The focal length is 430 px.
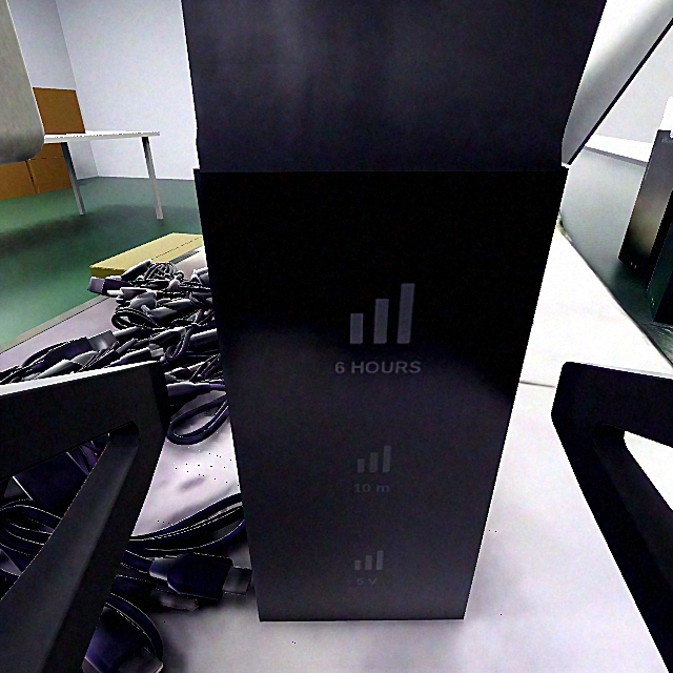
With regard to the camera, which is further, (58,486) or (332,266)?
(58,486)

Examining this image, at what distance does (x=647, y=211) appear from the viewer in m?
0.376

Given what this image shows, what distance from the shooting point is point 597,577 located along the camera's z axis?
0.421ft

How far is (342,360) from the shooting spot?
79mm

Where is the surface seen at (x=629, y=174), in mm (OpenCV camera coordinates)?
(725, -402, 1053)

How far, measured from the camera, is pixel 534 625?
116 millimetres

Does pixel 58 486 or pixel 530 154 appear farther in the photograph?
pixel 58 486

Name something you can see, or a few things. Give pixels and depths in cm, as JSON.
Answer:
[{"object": "black cord", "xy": [226, 578], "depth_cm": 11.9}]

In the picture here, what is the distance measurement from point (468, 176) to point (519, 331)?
2.9 centimetres

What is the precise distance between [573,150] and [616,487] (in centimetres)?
5.6

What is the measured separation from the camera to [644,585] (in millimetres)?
67

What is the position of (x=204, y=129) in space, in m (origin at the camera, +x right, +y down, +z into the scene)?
(-0.019, -0.029, 0.061)

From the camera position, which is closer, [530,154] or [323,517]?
[530,154]

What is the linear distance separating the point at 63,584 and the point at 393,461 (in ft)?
0.196

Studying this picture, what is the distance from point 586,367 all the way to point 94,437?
8.6 centimetres

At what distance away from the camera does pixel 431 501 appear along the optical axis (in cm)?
9.6

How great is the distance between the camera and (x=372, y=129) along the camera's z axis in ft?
0.199

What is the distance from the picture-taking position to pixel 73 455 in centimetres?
15.8
